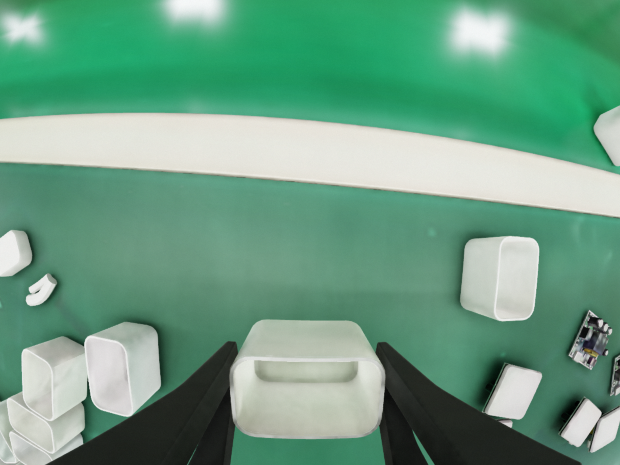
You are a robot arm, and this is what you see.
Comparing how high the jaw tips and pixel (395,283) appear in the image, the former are lower.
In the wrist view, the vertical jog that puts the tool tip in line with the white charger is 0.07 meters up.
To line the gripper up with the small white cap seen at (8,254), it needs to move 0.22 meters to the left.
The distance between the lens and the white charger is 0.19 meters.
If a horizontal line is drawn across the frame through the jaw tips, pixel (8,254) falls above it.
